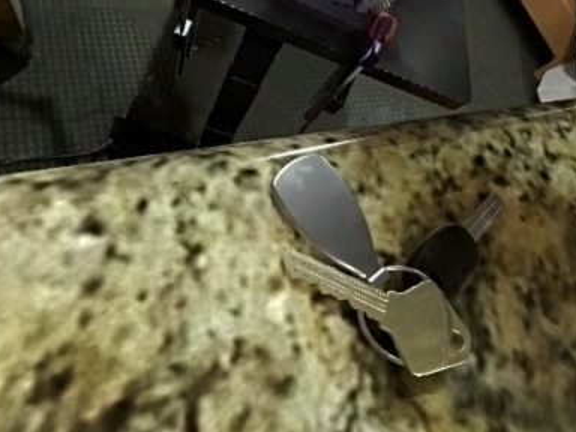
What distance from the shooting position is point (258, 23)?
0.42 metres

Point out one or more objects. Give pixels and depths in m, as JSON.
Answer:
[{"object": "keys", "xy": [411, 318], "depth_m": 0.104}]

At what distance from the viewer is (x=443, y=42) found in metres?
0.55

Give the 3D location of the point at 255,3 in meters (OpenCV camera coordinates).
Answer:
(-0.046, -0.284, 0.419)

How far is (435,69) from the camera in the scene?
52.7 centimetres

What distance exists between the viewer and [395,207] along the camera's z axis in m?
0.12

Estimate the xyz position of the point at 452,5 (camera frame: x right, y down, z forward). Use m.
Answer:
(0.279, -0.373, 0.595)

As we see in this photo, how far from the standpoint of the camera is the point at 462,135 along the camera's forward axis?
147 mm

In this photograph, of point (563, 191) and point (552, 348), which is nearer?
point (552, 348)

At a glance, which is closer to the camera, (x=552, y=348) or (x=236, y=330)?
(x=236, y=330)

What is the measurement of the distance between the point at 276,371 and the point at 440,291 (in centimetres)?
5.3

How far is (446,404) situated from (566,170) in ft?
0.40

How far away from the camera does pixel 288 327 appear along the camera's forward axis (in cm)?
9.7

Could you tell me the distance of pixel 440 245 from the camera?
118mm

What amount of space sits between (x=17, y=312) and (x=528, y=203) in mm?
178

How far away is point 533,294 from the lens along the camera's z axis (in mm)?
138

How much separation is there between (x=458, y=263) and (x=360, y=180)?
40 millimetres

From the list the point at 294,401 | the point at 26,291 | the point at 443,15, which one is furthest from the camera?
the point at 443,15
